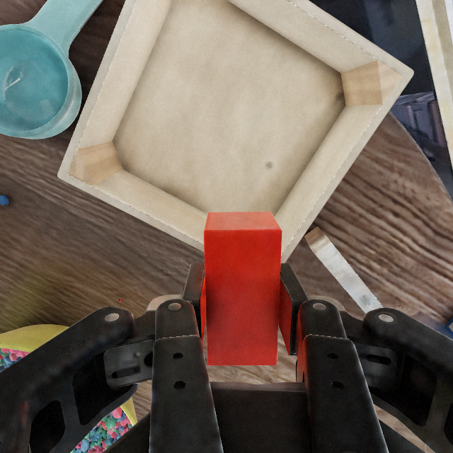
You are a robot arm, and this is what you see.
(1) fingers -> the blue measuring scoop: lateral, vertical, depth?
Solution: Left by 14.4 cm / up by 10.2 cm / forward by 8.5 cm
